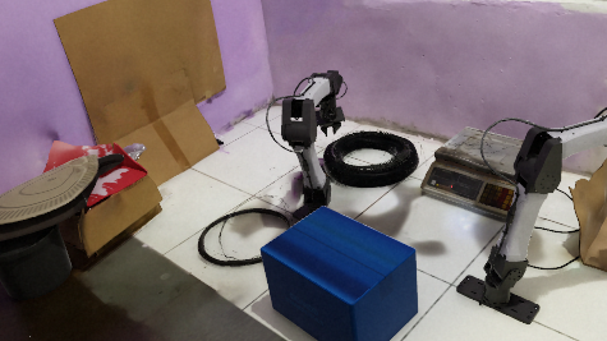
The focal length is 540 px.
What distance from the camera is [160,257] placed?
1755 mm

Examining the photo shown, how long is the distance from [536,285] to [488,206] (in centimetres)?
31.9

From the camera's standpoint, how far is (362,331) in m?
1.236

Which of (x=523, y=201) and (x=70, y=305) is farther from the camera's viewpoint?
(x=70, y=305)

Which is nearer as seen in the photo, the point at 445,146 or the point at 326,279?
the point at 326,279

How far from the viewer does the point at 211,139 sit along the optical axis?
2.339 meters

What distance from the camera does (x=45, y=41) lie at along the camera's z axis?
5.955ft

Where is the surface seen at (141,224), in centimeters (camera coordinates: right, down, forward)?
(-57.8, 19.1, 191.3)

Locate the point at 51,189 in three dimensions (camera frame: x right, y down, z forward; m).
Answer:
(-0.772, 0.058, 1.642)

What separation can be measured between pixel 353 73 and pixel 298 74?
1.085ft

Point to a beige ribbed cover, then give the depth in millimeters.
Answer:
(35, 197), 1611 millimeters

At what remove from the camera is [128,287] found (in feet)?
5.396

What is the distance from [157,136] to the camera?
2194 mm

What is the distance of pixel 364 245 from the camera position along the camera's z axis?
1.340 m

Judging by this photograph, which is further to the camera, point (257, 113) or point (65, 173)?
point (257, 113)

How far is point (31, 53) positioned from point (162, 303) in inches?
37.85

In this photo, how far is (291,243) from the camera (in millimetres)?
1386

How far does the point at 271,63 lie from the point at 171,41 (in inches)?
22.87
